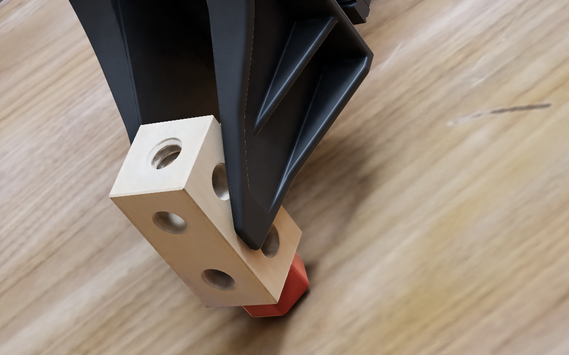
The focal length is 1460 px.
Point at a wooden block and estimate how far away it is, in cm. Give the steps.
Location: (195, 244)
Edge pixels: (138, 130), (281, 293)
Size in the image = sqrt((281 - 138)^2 + (293 - 130)^2) = 217 px
Real size: about 7.0 cm
Distance = focal length * real size / size in the image = 1460 * 7.0 / 217 = 47.1 cm
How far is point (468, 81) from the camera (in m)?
0.517
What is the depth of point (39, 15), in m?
0.691
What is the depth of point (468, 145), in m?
0.498
